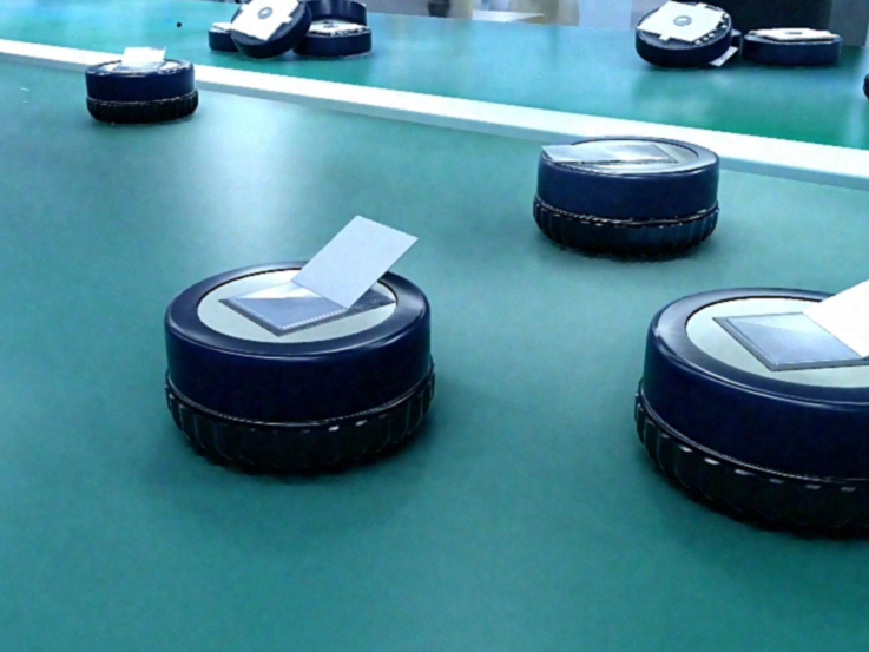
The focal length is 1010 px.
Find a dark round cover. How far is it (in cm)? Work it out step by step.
Location: (693, 229)
Opposite edges: (536, 222), (713, 230)
Size in the image = √((713 - 536)² + (230 - 222)²) = 177 px
True size ≈ 5.1 cm
Distance = focal length × true size / size in the image = 1010 × 5.1 / 177 = 29.1 cm
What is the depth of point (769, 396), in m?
0.16
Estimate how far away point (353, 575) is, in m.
0.16
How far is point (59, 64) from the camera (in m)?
0.67
